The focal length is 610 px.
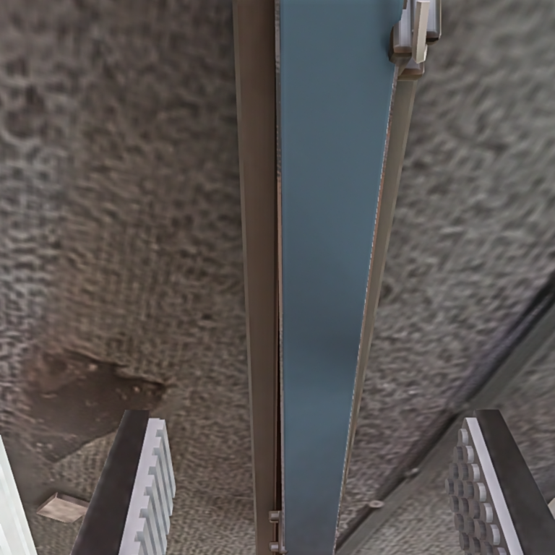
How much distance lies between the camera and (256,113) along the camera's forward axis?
0.113m

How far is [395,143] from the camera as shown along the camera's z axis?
0.118m

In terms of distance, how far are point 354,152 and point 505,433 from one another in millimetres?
59

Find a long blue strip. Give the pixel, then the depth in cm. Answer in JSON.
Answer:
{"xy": [348, 65], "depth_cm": 8.7}

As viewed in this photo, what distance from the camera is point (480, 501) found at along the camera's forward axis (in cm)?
10.5

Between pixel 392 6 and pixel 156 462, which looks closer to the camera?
pixel 392 6

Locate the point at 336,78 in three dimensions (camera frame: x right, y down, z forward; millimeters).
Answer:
(9, -29, 89)

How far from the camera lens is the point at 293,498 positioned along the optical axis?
179 millimetres

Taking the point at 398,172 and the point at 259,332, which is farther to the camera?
the point at 259,332

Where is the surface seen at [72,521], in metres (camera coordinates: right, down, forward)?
(-0.098, 0.117, 0.290)

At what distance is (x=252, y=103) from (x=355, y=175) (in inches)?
1.02

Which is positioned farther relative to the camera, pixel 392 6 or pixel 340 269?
pixel 340 269

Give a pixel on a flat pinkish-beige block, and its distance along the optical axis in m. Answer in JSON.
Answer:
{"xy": [55, 508], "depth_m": 0.281}

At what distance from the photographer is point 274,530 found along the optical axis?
9.46 inches

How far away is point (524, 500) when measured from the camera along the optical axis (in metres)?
0.100

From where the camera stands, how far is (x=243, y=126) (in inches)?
4.54

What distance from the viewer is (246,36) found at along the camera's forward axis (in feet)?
0.339

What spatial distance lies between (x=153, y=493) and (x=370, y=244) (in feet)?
0.192
